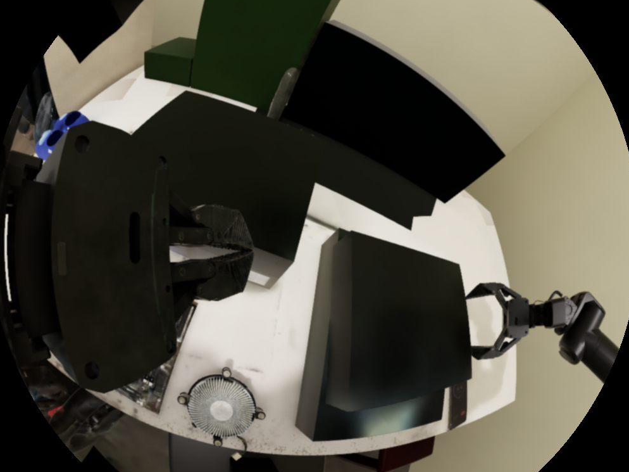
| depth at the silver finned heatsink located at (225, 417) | 19.9 centimetres |
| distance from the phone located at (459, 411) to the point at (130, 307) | 67.7 centimetres |
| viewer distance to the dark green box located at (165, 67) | 43.0 centimetres |
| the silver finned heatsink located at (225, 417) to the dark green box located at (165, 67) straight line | 83.7 centimetres |
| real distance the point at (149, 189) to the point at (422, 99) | 60.6 centimetres |
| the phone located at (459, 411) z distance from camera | 36.0 centimetres |
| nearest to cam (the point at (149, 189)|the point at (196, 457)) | the point at (149, 189) |
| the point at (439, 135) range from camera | 52.1 centimetres |
